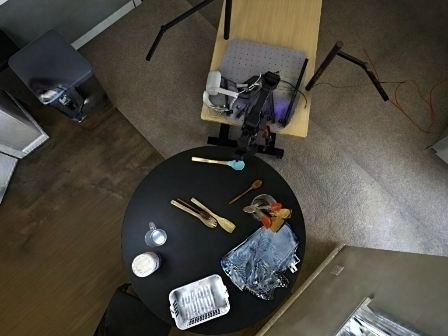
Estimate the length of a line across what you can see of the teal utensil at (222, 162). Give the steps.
Real size: about 29.9 cm
Opposite edges: (191, 159), (244, 165)
Size in pixels = sqrt((244 - 191)^2 + (165 - 159)^2) = 53 px
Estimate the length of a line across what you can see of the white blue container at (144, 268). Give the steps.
Real size: about 10.7 cm
Opposite edges: (141, 253), (151, 273)
Size in pixels = sqrt((151 - 141)^2 + (273 - 253)^2) = 22 px
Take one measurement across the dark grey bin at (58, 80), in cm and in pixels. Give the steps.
Real size: about 39.7 cm
Opposite edges: (41, 102), (87, 61)
Size in pixels = sqrt((87 - 41)^2 + (102 - 61)^2) = 62 px
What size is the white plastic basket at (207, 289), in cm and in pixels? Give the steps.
Real size: about 30.3 cm
Opposite edges: (171, 312), (227, 291)
Size in pixels = sqrt((227 - 171)^2 + (312 - 291)^2) = 60 px
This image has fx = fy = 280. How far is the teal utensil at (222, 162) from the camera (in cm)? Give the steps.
Depth = focal length * real size / size in pixels = 280 * 29.9 / 53 = 158.0 cm
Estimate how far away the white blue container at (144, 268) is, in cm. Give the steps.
Depth = focal length * real size / size in pixels = 280 * 10.7 / 22 = 136.2 cm
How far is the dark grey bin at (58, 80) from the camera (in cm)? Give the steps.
Depth = focal length * real size / size in pixels = 280 * 39.7 / 62 = 179.3 cm
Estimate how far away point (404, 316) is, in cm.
121.7
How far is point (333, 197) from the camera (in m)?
2.483
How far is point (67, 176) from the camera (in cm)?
242.8
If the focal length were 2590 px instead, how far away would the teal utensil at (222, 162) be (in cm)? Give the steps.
Depth = focal length * real size / size in pixels = 2590 * 29.9 / 53 = 1461.2 cm
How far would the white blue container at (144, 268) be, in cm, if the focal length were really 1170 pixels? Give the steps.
Depth = focal length * real size / size in pixels = 1170 * 10.7 / 22 = 569.0 cm
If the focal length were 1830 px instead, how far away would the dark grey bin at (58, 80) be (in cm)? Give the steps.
Depth = focal length * real size / size in pixels = 1830 * 39.7 / 62 = 1171.8 cm
